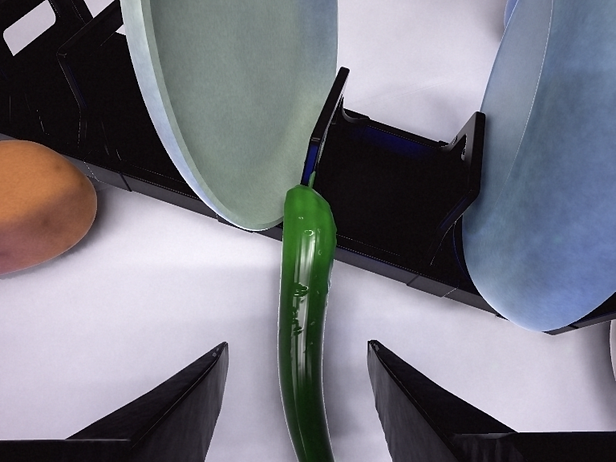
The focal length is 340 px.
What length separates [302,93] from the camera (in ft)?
0.833

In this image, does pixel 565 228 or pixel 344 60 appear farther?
pixel 344 60

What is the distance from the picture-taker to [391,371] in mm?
103

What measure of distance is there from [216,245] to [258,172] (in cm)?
5.7

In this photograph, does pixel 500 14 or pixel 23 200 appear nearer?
pixel 23 200

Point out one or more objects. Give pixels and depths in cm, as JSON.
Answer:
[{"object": "green vegetable", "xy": [314, 226], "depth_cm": 18.5}]

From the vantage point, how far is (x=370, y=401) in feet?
0.638

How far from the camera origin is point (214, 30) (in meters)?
0.153

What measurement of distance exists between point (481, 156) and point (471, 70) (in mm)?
230

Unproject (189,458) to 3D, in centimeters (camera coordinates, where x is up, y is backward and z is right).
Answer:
(-6.2, -9.3, -3.2)

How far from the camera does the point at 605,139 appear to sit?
9.0cm

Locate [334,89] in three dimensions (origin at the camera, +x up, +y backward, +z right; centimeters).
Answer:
(8.2, -19.8, 1.6)

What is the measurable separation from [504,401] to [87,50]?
31.9 cm

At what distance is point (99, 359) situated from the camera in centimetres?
18.5

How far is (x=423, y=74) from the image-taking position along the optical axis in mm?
348

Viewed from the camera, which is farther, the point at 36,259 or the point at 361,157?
the point at 361,157

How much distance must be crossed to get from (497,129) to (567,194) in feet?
0.273

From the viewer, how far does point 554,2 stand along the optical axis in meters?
0.116
